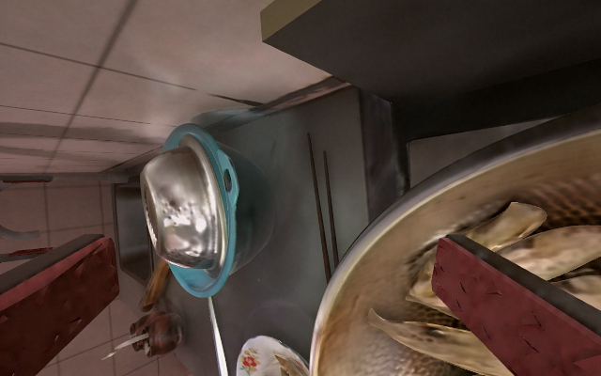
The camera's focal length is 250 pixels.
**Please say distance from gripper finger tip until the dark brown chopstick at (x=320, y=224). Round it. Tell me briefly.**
Approximately 23 centimeters.

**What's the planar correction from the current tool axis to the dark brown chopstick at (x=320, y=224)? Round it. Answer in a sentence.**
Move the gripper 4 centimeters to the right and 7 centimeters down.

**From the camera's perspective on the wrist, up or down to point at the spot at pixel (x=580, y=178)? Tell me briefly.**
Up, toward the spot at pixel (x=580, y=178).

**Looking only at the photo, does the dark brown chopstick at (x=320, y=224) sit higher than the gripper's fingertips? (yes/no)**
Yes.

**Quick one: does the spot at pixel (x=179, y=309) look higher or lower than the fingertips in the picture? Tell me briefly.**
In the picture, the spot at pixel (x=179, y=309) appears lower than the fingertips.

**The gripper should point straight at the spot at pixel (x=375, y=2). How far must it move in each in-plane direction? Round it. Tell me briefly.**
About 5 centimeters to the right and 10 centimeters up.

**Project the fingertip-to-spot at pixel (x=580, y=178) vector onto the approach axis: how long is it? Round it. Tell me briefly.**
Estimated 5 centimeters.

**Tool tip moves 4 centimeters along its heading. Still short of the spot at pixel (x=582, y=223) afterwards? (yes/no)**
Yes

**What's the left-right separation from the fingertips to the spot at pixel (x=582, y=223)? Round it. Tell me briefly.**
For the spot at pixel (x=582, y=223): 17 centimeters to the right.

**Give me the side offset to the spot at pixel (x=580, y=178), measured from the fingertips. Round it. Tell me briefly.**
It comes to 14 centimeters to the right.

